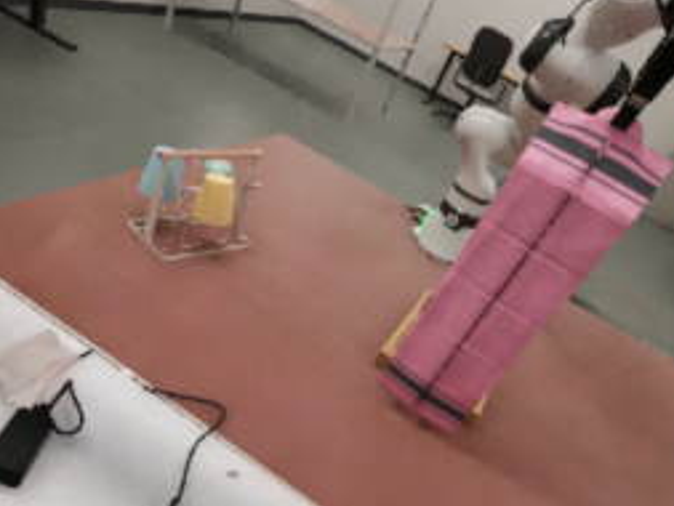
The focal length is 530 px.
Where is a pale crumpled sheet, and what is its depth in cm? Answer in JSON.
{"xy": [25, 374], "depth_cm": 69.2}
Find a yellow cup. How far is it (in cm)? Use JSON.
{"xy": [209, 198], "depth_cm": 98.9}
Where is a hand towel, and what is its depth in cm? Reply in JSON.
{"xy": [520, 262], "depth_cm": 72.9}
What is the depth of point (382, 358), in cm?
98.8
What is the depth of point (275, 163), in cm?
157.0
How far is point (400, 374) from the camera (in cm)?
89.7
